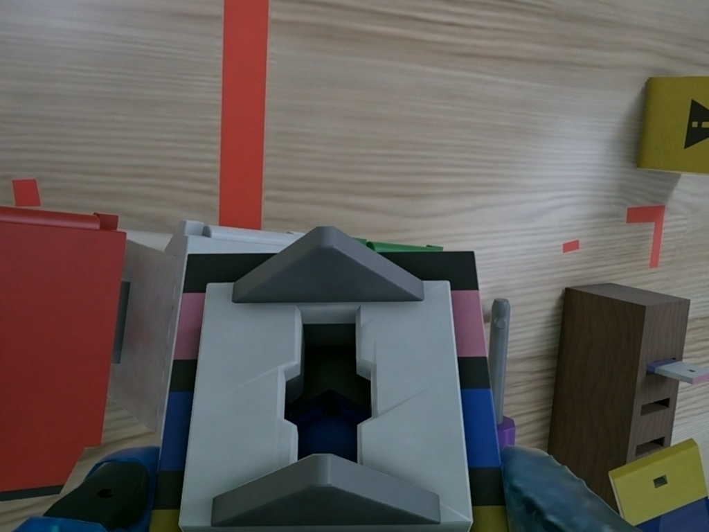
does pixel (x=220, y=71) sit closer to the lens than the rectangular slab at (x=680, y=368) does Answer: Yep.
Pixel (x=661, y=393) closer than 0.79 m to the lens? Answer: Yep.
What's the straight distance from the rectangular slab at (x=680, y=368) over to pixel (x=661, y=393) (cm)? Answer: 2.3 cm.
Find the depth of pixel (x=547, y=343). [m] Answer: 0.467 m.
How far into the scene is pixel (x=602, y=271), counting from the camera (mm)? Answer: 489 mm.
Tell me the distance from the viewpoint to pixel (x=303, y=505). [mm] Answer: 79 mm.
